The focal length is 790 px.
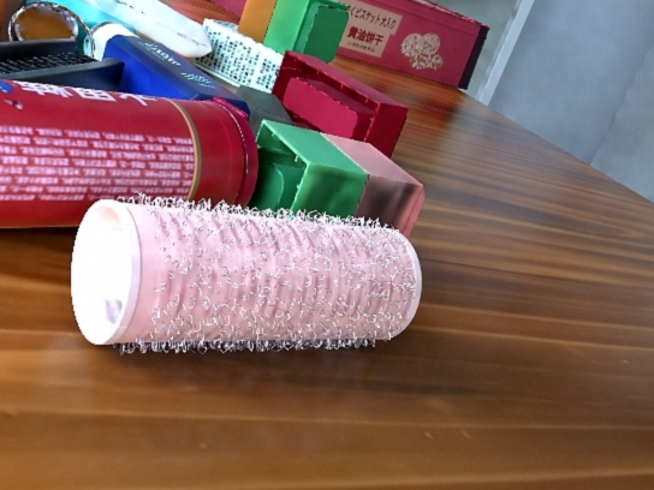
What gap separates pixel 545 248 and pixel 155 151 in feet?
0.665

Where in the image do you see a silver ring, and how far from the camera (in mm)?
(54, 24), 311 mm

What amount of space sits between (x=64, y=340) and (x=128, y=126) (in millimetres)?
56

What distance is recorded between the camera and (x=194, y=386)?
0.150 m

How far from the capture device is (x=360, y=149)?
0.764ft

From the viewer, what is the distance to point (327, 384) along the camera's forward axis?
0.168 metres

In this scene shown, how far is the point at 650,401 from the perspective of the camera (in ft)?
0.735

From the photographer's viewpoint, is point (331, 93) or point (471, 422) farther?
point (331, 93)

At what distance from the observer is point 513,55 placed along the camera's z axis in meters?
2.111

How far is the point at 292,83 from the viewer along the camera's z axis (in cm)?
35.6

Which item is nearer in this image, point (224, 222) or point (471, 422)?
point (224, 222)

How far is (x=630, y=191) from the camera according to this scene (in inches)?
22.15

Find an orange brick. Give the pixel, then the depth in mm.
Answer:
(255, 1), 397 mm

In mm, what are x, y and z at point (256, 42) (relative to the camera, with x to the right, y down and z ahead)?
(-35, -101, 394)

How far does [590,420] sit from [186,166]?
12.0 centimetres

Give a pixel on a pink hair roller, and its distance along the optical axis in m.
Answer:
[178, 254], 0.142 m

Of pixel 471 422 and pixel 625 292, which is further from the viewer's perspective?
pixel 625 292

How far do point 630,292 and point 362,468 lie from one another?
212 mm

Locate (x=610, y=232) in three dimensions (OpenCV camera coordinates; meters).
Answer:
(0.148, -0.007, 0.412)

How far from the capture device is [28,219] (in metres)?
0.170
